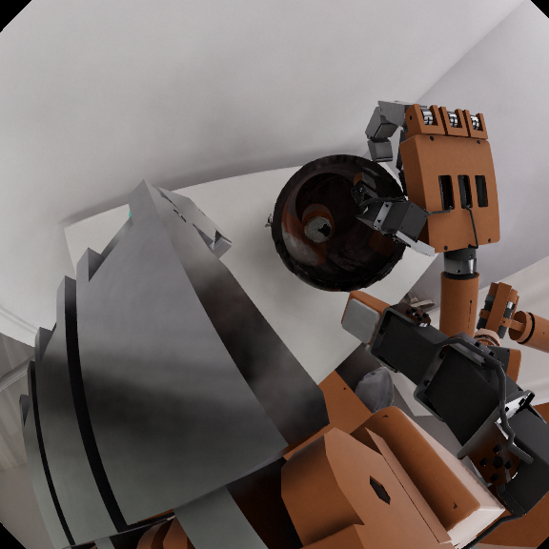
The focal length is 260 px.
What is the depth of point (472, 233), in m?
0.227
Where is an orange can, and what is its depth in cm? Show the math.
Pixel: (322, 219)
Endpoints: (302, 223), (334, 223)
Span in pixels = 334 - 302 = 32 px
Real span: about 6.2 cm
Distance = focal length * real span / span in pixels = 260 * 6.2 / 32 = 50.4 cm
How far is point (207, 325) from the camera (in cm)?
2.8
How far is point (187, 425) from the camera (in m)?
0.023
